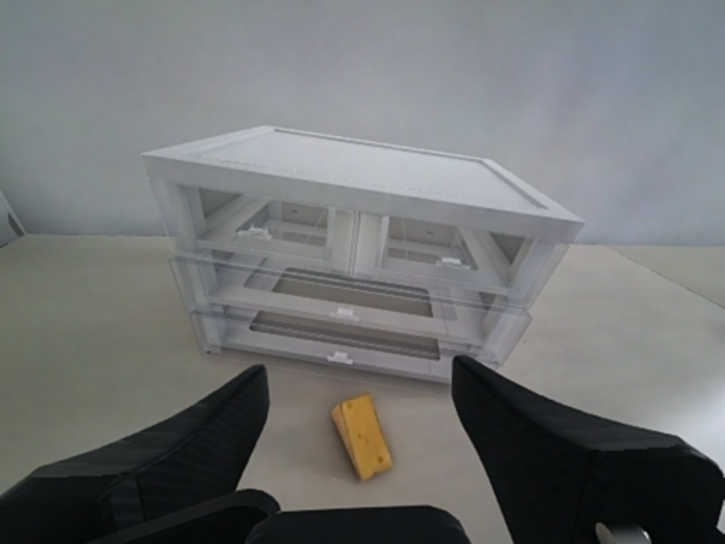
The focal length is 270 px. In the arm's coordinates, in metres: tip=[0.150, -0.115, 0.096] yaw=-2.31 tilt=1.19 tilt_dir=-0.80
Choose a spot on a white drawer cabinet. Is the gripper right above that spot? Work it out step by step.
White drawer cabinet: pixel (343, 295)
Where the gripper would land: (332, 526)
Offset right in the image ≈ -0.005 m (measured parallel to the ground, though from here the point appears right of the landing spot)
Offset up in the image ≈ 0.140 m
Image right, in the arm's axes = (cos(yaw), sin(yaw)) = (cos(-2.31), sin(-2.31)) = (-0.674, -0.739)
Image up, in the arm's axes = (-sin(yaw), cos(yaw)) = (0.739, -0.674)
Move = offset right × image right + offset up × image up = -0.005 × (-0.674, -0.739) + 0.140 × (0.739, -0.674) = (0.107, -0.091) m
New position = tip + move = (0.150, -0.115) + (0.107, -0.091) = (0.257, -0.206) m
Length of the move = √(0.107² + (-0.091)²) = 0.140 m
Lined up (within 0.02 m)? 0.140 ≥ 0.02, so no
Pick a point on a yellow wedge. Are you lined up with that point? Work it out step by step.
Yellow wedge: pixel (364, 444)
Where the gripper would land: (332, 526)
Offset right in the image ≈ 0.027 m
Offset up in the image ≈ 0.054 m
Image right, in the arm's axes = (cos(yaw), sin(yaw)) = (cos(-2.31), sin(-2.31)) = (-0.674, -0.739)
Image up, in the arm's axes = (-sin(yaw), cos(yaw)) = (0.739, -0.674)
Move = offset right × image right + offset up × image up = 0.027 × (-0.674, -0.739) + 0.054 × (0.739, -0.674) = (0.022, -0.056) m
New position = tip + move = (0.150, -0.115) + (0.022, -0.056) = (0.172, -0.171) m
Length of the move = √(0.022² + (-0.056)²) = 0.060 m
Lined up (within 0.02 m)? 0.060 ≥ 0.02, so no
